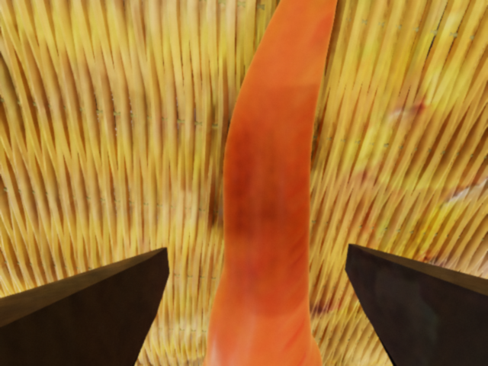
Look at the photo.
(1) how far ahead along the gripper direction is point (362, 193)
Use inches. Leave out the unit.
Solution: 0.7
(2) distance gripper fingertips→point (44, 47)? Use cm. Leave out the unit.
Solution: 9.5
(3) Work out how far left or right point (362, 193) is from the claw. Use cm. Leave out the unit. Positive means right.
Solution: +4.3
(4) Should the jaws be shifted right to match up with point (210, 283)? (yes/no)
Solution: No.
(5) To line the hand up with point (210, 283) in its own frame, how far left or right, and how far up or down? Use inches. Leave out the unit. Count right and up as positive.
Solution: -0.8, -1.2
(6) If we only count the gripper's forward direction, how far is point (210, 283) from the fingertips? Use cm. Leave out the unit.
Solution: 2.4
